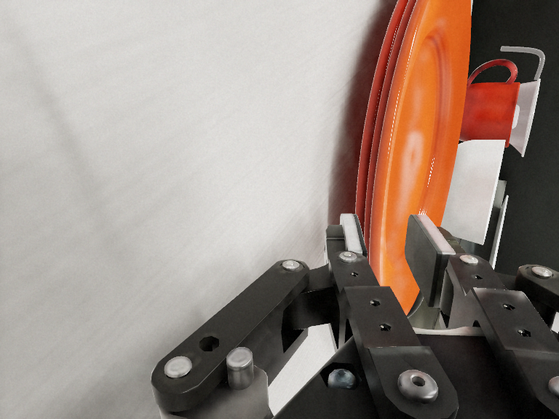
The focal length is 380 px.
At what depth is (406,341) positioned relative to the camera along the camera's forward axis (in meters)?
0.081

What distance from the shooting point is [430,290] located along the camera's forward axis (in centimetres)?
13.5

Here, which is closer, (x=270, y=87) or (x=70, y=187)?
(x=70, y=187)

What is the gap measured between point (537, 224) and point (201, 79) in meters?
0.795

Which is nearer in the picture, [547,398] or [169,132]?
[547,398]

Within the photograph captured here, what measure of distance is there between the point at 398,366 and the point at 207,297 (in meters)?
0.082

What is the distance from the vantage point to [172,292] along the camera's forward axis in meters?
0.122

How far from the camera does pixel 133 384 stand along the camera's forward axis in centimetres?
11.5

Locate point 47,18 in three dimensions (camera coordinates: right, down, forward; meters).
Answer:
(-0.046, -0.038, 0.076)

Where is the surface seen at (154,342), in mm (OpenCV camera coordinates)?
(-39, 41, 119)

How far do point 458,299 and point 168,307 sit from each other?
3.44 inches

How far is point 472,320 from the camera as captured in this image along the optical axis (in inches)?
3.89

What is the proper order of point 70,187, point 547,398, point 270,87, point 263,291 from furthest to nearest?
point 270,87 > point 263,291 > point 70,187 > point 547,398

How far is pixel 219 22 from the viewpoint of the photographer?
118 mm

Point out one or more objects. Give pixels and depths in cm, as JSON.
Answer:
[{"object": "measuring cup", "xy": [525, 118], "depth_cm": 46.8}]

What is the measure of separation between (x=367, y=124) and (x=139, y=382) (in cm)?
15.1

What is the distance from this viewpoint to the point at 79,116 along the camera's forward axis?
8.6 centimetres

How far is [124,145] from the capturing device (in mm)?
97
